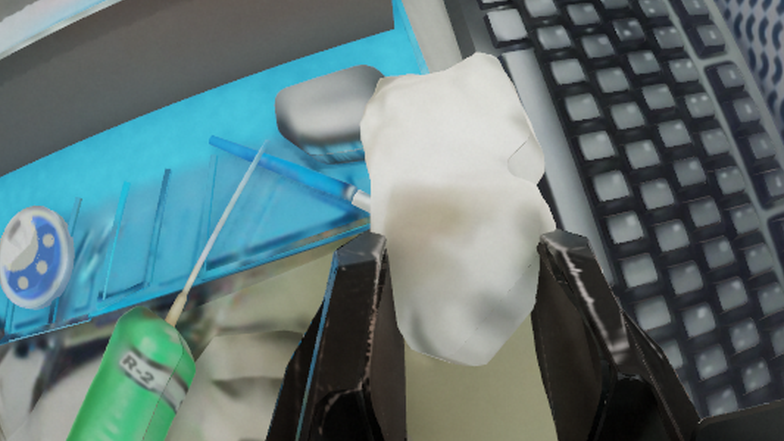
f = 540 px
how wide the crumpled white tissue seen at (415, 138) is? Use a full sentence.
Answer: The crumpled white tissue seen at (415, 138) measures 3.1 centimeters across.
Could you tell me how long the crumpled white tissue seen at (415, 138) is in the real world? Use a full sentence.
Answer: Measured end to end, the crumpled white tissue seen at (415, 138) is approximately 5.4 centimeters.
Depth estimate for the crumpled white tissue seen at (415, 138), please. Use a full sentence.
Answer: The camera is separated from the crumpled white tissue seen at (415, 138) by 9.6 centimeters.
